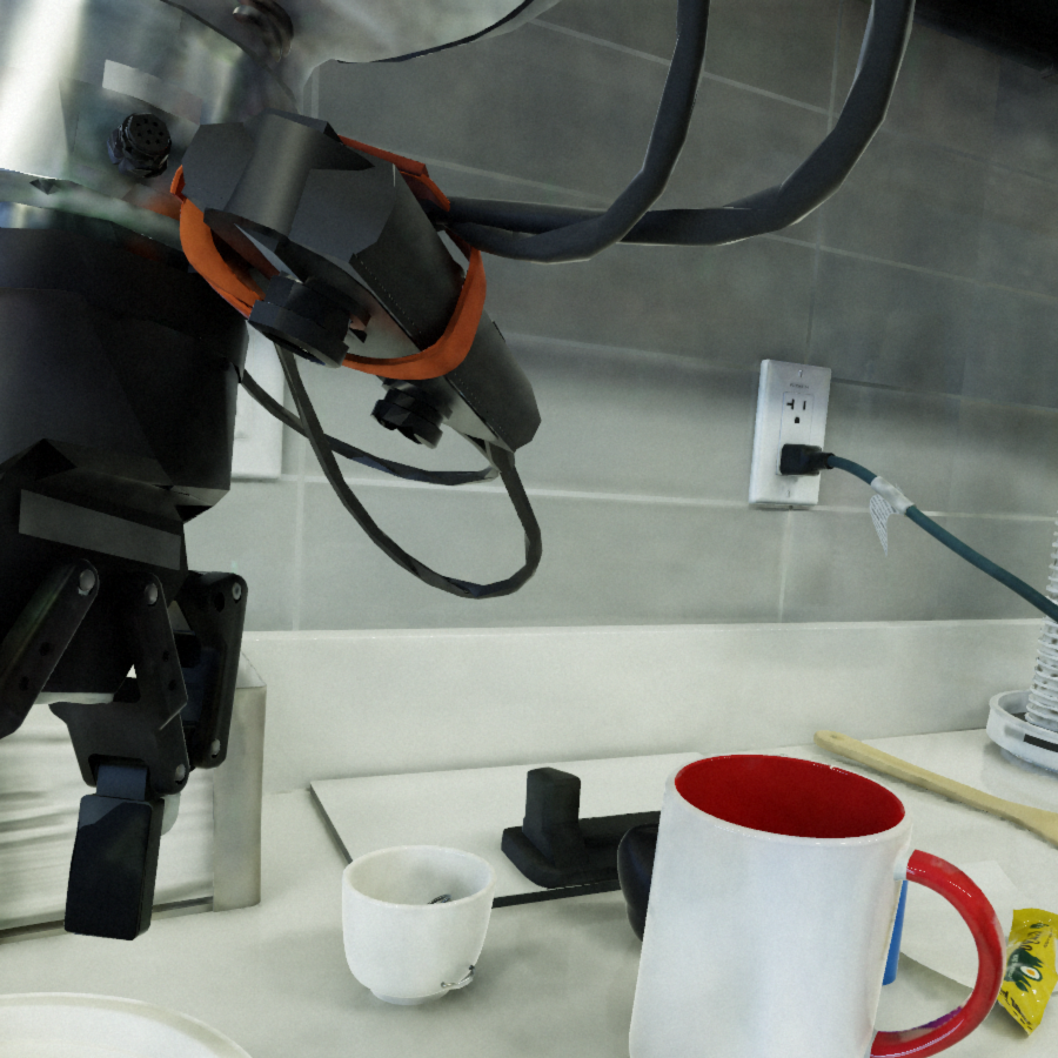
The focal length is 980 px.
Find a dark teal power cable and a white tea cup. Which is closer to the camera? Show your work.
Dark teal power cable: pixel (896, 499), depth ≈ 70.2 cm
White tea cup: pixel (379, 952), depth ≈ 38.5 cm
Compare the depths: 38.5 < 70.2
Answer: white tea cup
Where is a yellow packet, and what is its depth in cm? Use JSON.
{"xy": [1020, 985], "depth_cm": 42.8}
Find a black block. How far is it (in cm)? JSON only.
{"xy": [551, 809], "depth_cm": 52.3}
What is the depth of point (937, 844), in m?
0.63
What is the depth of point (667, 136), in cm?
14.5
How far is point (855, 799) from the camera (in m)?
0.39
